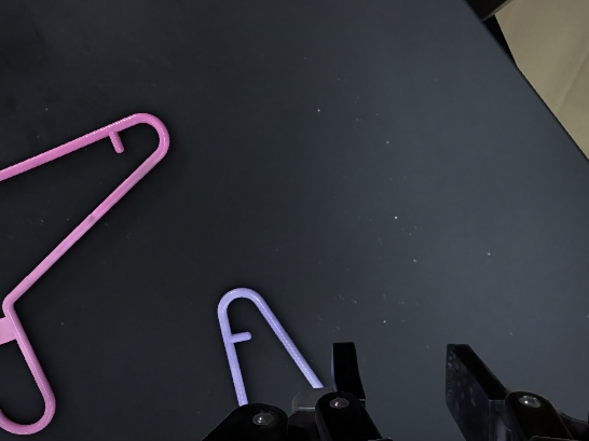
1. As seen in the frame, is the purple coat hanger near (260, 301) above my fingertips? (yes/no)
yes
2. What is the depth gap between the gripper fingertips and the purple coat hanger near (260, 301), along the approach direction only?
196 mm
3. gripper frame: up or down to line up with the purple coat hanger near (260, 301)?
down
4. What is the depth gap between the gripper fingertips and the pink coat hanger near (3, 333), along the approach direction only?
208 mm
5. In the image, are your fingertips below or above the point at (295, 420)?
above
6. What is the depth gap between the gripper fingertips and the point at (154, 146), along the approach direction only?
201 mm
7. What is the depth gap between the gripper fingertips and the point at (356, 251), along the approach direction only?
195 mm
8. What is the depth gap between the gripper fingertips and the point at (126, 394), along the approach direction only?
211 mm
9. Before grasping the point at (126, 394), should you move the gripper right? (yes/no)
no
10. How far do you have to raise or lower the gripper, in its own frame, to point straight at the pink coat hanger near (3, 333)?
down 63 mm
